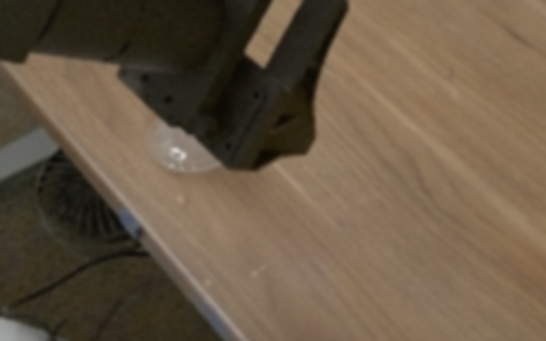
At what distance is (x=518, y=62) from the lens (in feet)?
3.41

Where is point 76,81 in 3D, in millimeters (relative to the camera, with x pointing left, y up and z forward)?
(153, 70, 1022)

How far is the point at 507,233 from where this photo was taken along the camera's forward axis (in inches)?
36.33

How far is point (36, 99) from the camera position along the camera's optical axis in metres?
1.01

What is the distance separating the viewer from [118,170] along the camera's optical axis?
96.1cm

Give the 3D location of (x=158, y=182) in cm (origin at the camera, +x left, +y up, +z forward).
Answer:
(8.3, -0.9, 95.3)

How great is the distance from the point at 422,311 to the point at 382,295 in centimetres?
3.0

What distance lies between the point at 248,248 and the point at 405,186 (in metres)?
0.13

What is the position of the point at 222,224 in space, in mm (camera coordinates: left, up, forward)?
(36, -38, 927)

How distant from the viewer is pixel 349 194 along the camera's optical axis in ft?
3.11

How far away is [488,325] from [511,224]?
0.299 ft

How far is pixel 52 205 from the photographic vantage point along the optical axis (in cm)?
200.2

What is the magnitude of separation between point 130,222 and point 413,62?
0.883 ft

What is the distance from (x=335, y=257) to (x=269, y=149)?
9.48 inches

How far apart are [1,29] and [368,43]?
1.874ft

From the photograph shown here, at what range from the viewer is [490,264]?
35.61 inches

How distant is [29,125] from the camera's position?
2189mm

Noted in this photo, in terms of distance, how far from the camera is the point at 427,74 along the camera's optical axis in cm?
103.0
